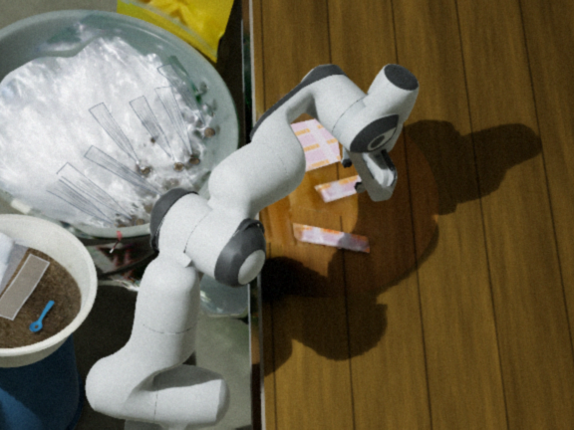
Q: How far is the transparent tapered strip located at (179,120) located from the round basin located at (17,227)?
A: 0.51 m.
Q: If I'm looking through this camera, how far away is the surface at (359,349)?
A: 3.26 m.
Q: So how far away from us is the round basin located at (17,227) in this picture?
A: 3.28 m.
